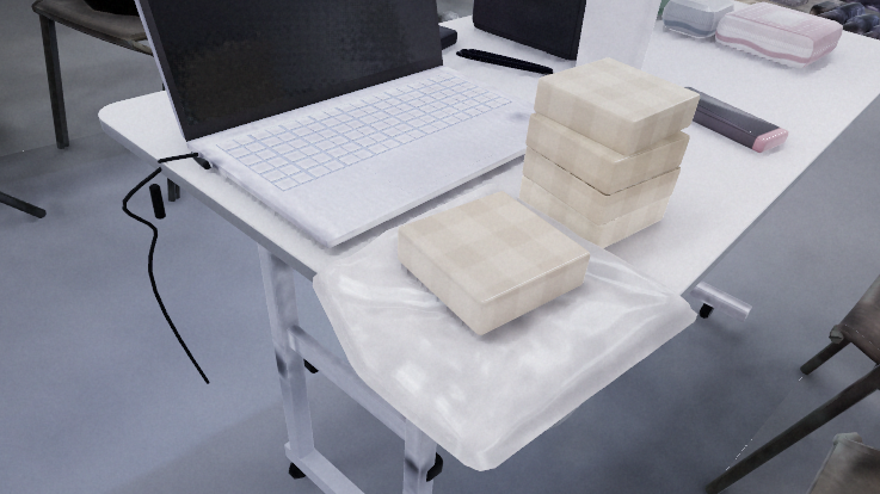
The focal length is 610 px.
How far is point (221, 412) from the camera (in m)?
1.185
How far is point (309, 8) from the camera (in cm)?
64.5
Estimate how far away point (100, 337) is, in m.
1.301
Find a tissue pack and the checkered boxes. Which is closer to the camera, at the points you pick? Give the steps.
Tissue pack: at (787, 34), depth ~ 96.2 cm
Checkered boxes: at (588, 96), depth ~ 49.0 cm
Depths: 49.0 < 96.2
Answer: checkered boxes
